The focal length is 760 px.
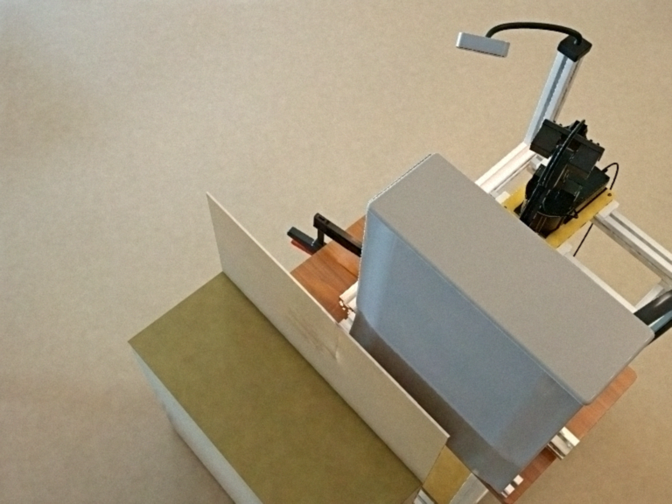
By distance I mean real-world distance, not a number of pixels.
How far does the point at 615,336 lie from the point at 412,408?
0.411 meters

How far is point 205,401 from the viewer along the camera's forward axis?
1.552 meters

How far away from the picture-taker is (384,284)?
1151mm

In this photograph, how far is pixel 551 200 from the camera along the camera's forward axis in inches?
58.06

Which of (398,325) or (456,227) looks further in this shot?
(398,325)

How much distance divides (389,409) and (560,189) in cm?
52.2

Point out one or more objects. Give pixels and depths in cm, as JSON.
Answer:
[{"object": "grey washing machine", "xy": [486, 286], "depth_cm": 98.3}, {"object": "olive-green box", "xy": [216, 383], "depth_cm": 157.1}]

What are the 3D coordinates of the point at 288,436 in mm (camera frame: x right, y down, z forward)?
(-95, 367, 1521)

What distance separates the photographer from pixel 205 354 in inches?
63.07

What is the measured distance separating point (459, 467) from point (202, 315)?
79.5 cm

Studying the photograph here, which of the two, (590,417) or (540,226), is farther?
(540,226)

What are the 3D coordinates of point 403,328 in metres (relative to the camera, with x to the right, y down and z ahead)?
(0.106, 0.120, 1.191)

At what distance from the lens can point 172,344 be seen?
1612 mm

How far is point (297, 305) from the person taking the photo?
55.99 inches

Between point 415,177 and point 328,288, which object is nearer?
point 415,177

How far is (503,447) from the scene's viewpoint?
1174 mm

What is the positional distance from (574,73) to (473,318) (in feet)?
2.278

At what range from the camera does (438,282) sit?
1.014 m
